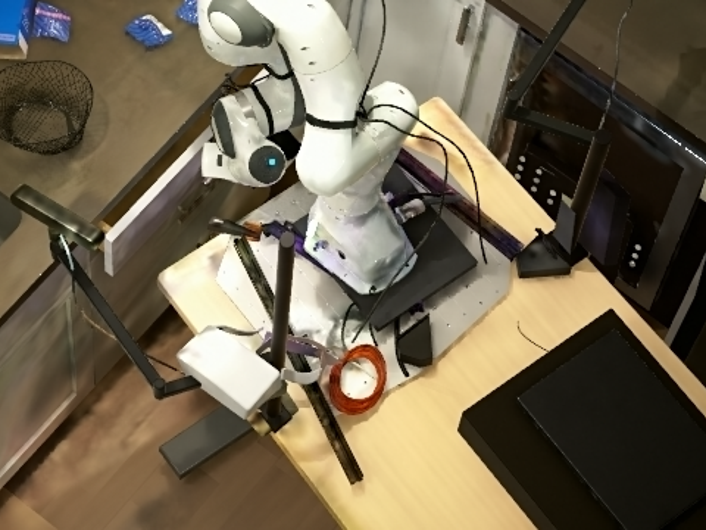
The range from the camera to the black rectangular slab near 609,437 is 4.41m.
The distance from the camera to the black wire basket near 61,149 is 4.59m.
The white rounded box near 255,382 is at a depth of 4.19m.
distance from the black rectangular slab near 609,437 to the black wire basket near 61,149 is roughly 1.15m
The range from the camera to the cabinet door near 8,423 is 5.00m.
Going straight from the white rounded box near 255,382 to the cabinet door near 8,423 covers 0.98m.
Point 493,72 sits 5.16m from the camera.
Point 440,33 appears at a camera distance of 5.14m.
